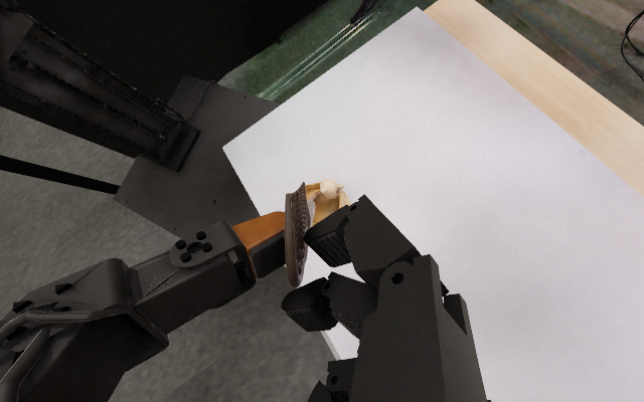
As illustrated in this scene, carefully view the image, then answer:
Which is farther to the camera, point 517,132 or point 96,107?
point 96,107

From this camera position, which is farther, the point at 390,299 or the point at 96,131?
the point at 96,131

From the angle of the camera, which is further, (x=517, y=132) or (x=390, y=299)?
(x=517, y=132)

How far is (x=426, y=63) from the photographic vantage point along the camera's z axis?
0.430 m

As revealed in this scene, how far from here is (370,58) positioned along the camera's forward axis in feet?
1.497

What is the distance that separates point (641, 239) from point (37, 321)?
57.8 cm

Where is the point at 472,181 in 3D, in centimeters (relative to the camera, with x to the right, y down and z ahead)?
(24.6, -3.2, 37.1)

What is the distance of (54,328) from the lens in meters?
0.069

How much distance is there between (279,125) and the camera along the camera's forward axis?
1.532ft

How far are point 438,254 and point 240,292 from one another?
0.333m

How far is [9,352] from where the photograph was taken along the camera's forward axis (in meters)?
0.068

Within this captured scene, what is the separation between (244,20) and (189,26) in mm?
250

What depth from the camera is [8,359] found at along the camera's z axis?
0.217 ft

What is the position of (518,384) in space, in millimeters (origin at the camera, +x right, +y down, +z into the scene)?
(266, 248, 306)

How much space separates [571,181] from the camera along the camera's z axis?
34.3 cm

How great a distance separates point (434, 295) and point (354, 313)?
57 mm

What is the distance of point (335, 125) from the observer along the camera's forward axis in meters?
0.441
